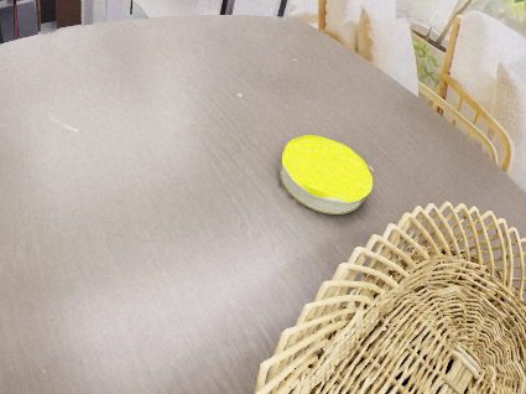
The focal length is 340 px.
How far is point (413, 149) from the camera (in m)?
0.42
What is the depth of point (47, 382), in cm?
15.7
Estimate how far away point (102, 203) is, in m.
0.25
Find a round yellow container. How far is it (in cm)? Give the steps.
Pixel: (321, 174)
Endpoints: (281, 161), (369, 190)
Size in pixels = √((369 - 281)² + (190 - 161)²) = 93 px
Real size ≈ 8.5 cm
Depth = focal length × real size / size in pixels = 340 × 8.5 / 93 = 31.1 cm
